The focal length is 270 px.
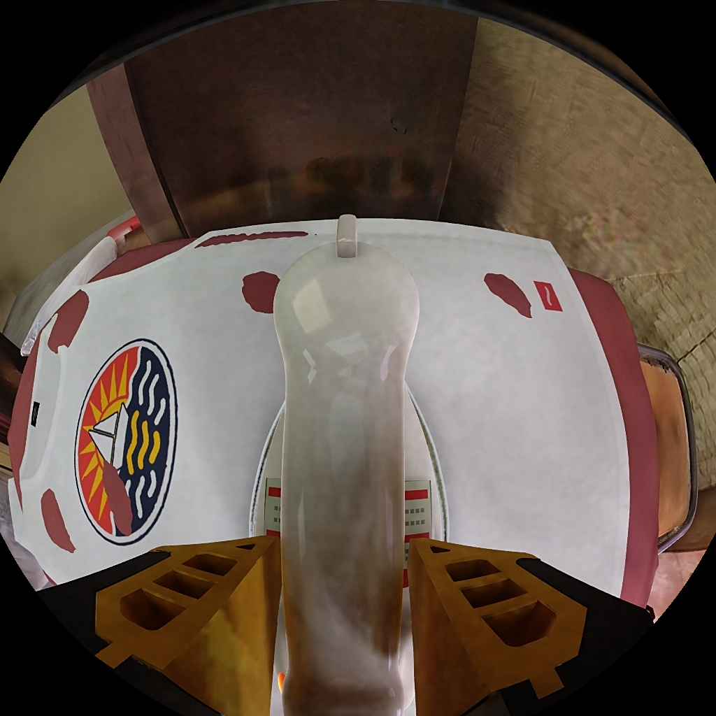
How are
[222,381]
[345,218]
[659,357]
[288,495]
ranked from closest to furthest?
1. [288,495]
2. [345,218]
3. [222,381]
4. [659,357]

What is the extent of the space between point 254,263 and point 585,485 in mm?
347

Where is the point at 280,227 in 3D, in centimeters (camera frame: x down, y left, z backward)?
(-14.1, 8.4, -26.6)

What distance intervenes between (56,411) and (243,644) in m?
0.338

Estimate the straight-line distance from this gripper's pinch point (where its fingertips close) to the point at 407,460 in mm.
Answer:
53

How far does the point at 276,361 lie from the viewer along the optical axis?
0.633 ft

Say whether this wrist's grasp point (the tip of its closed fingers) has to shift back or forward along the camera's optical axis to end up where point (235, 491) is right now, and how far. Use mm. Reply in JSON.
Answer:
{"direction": "forward", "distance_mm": 83}

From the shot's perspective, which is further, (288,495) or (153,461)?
(153,461)

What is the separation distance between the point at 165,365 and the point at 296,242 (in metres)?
0.167

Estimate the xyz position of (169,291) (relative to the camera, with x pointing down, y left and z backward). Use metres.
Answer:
(-0.066, 0.187, -0.223)

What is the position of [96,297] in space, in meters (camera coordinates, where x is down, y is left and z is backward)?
(-0.078, 0.337, -0.233)

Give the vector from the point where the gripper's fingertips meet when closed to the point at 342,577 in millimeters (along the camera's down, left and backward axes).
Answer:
(-10, -1, 23)

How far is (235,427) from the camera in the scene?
6.74 inches

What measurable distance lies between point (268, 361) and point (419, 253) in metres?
0.162

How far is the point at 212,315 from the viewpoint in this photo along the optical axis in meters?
0.209

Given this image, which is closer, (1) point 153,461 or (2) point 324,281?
(2) point 324,281

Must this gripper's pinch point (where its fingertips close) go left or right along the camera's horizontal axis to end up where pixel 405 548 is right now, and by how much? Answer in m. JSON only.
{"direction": "right", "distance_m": 0.024}

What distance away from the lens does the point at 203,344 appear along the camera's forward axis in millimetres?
197

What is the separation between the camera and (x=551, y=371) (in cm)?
18.7

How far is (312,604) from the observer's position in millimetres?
44

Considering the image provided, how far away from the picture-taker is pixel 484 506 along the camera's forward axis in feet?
0.480

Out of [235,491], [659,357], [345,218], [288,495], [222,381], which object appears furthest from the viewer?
[659,357]

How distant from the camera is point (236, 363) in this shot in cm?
19.2

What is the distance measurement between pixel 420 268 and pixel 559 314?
0.472ft

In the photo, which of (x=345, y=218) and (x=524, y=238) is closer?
(x=345, y=218)

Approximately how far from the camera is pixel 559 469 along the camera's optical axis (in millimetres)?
155

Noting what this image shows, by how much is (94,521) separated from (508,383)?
1.200ft
